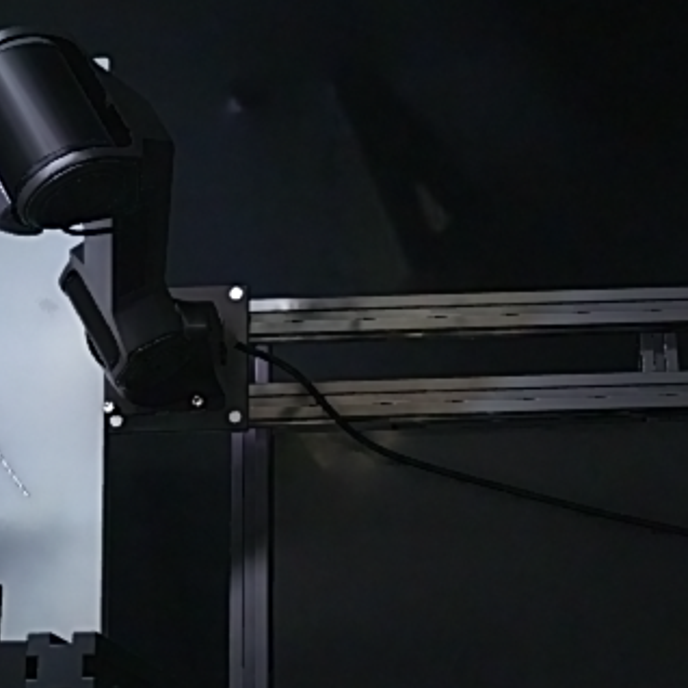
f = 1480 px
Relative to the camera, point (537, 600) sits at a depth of 115 centimeters.
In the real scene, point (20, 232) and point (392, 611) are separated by 49 centimeters, point to point.
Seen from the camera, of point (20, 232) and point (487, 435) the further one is point (487, 435).
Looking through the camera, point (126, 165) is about 79 centimeters away.
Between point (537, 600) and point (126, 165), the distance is 54 centimeters.
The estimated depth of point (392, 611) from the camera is 116 centimeters.
